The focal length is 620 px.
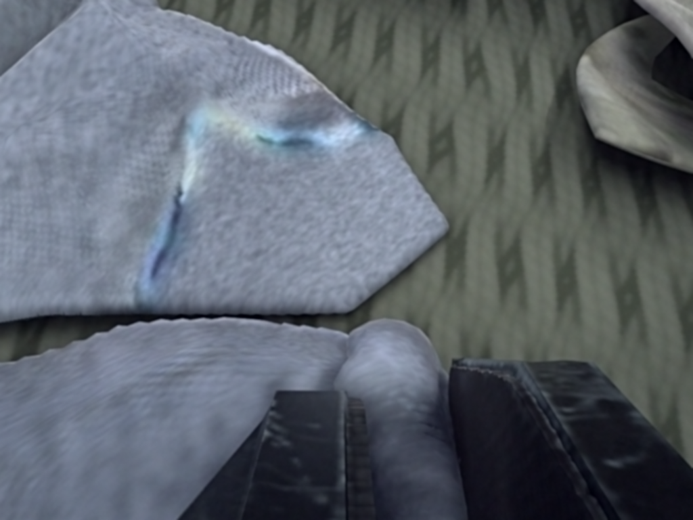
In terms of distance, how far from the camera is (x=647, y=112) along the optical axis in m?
0.124

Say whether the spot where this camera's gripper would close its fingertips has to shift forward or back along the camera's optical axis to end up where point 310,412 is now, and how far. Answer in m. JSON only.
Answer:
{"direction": "back", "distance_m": 0.035}

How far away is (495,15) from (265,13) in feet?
0.185

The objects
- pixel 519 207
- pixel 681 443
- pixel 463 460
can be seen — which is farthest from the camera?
pixel 519 207

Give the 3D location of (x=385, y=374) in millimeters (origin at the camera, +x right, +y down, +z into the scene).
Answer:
(4, 12, 67)

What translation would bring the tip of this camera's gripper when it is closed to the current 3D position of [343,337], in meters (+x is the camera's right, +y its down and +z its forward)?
(-0.008, -0.008, 0.004)

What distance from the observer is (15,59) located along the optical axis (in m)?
0.133

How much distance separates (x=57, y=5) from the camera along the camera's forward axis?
0.132 meters

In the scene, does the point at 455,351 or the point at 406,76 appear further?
the point at 406,76

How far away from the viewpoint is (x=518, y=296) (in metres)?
0.116

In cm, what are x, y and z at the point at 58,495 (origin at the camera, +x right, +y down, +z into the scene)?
(-3.3, 2.7, 7.2)

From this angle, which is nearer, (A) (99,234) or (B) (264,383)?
(B) (264,383)

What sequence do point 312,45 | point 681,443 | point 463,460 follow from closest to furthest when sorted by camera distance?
point 463,460 < point 681,443 < point 312,45

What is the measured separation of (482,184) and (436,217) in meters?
0.016

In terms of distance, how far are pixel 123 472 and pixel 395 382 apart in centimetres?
3.4

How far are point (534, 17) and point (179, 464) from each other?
13.2cm

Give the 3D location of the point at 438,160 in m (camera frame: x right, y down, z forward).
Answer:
(0.020, -0.021, 0.132)

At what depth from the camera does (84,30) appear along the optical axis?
125mm

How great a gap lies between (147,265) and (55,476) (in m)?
0.044

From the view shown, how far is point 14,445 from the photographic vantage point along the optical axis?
0.077m

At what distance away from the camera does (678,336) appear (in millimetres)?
112

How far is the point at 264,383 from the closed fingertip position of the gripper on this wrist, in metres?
0.019

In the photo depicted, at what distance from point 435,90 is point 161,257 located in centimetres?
7.2

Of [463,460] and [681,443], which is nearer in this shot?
[463,460]

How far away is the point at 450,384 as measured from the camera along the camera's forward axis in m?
0.079

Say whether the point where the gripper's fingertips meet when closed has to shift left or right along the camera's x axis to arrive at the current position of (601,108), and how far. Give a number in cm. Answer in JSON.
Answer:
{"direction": "right", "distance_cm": 4.2}

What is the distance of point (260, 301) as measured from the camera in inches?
4.30
